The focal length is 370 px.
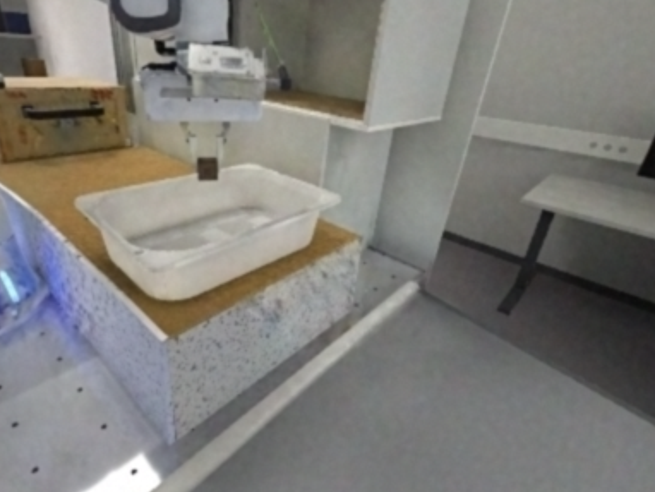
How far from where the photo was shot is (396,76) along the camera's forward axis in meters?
0.741

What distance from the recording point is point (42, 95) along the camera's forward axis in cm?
100.8

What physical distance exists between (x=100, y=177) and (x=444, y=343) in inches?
38.81

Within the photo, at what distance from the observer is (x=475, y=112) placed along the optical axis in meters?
0.966

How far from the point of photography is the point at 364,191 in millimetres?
1059

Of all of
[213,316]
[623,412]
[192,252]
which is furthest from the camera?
[623,412]

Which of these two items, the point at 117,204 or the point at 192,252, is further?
the point at 117,204

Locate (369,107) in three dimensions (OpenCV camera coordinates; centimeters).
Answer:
(7.8, -27.0, 71.5)

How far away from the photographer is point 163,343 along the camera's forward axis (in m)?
0.471

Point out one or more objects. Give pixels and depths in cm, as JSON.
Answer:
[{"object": "wooden drawer", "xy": [43, 132], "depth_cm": 104.7}, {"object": "white plastic bin", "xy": [264, 211], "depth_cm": 86.2}]

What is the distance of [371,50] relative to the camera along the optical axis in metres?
1.031

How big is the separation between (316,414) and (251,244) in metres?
0.312

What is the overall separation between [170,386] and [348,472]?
0.954 ft

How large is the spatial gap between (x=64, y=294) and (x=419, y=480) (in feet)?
2.467

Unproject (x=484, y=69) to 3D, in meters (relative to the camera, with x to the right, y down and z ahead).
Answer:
(0.376, -0.431, 0.923)

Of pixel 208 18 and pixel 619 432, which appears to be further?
pixel 619 432

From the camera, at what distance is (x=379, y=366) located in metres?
0.769

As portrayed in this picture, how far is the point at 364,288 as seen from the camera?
1.000 metres
